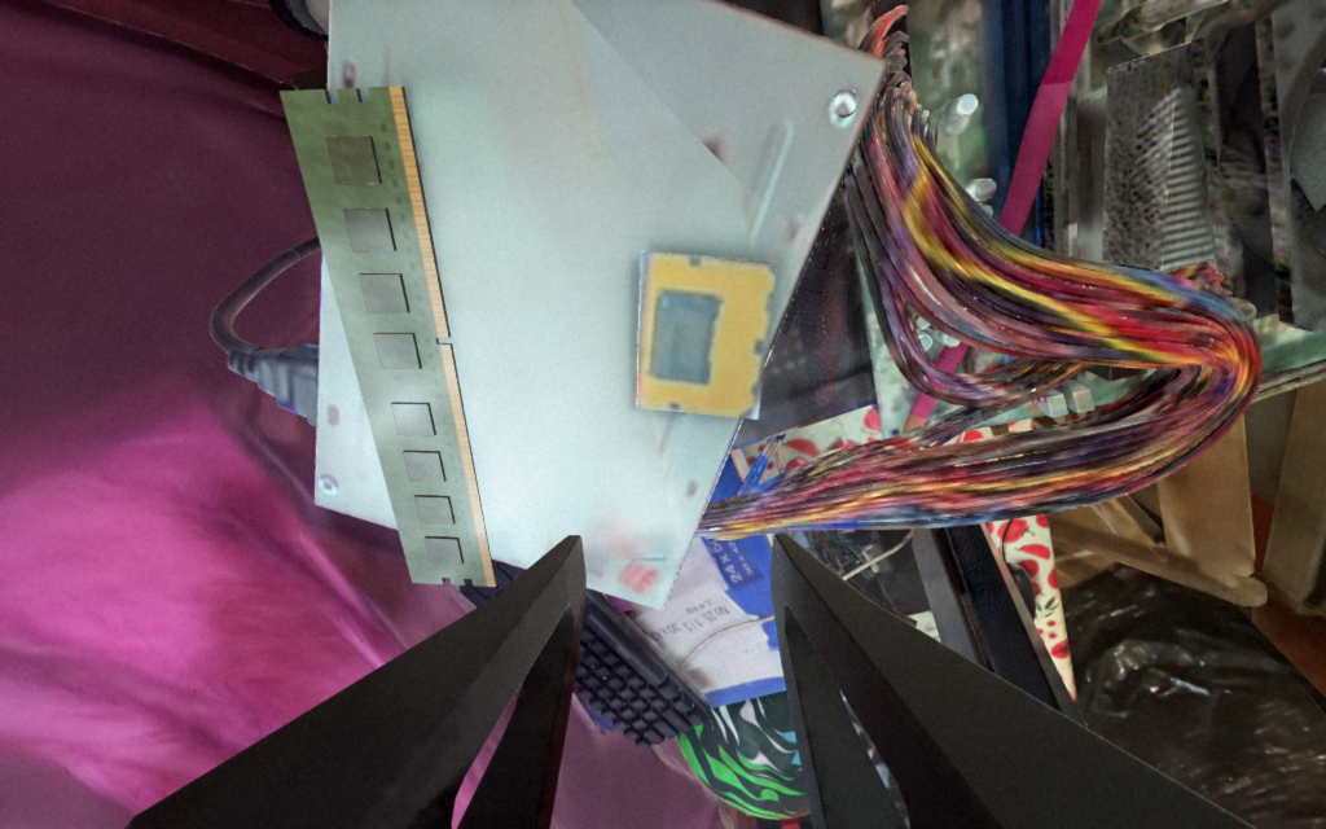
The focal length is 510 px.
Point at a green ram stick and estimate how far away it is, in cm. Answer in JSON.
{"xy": [370, 167], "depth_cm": 11.1}
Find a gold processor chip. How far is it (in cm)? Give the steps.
Pixel: (720, 329)
Endpoints: (695, 413), (708, 256)
Apparent span = √((708 − 695)² + (413 − 256)²) = 158 px
True span ≈ 3.7 cm
Distance from the camera = focal length × true span ÷ apparent span = 510 × 3.7 ÷ 158 = 11.9 cm
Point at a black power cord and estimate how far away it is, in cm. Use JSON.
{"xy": [273, 268], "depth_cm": 22.3}
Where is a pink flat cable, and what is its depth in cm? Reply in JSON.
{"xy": [1031, 174], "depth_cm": 14.6}
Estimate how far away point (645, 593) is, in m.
0.153
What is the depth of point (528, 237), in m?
0.116
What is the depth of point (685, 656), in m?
0.555
